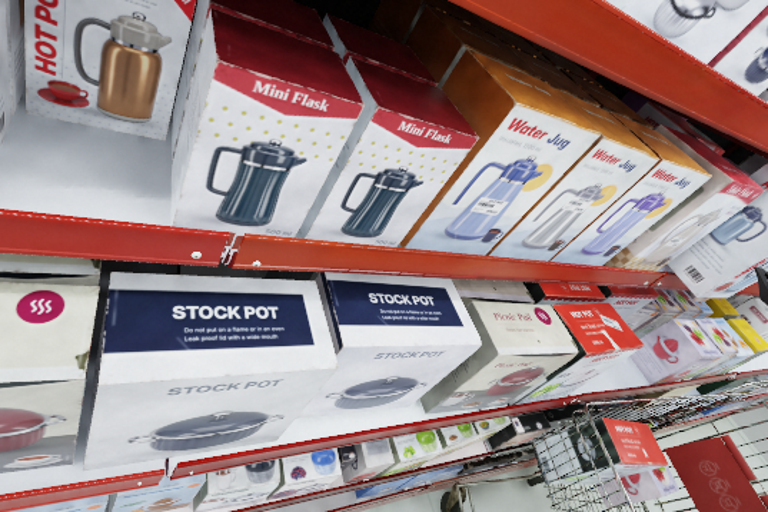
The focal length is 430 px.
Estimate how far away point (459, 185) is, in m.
0.507
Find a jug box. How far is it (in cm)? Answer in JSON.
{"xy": [674, 232], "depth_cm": 74.2}
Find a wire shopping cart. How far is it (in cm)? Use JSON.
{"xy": [741, 508], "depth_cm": 112.9}
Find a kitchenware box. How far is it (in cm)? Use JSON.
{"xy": [751, 49], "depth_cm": 45.9}
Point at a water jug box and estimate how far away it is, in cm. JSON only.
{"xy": [537, 233], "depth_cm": 64.1}
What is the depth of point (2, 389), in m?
0.368
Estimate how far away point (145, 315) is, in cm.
45.0
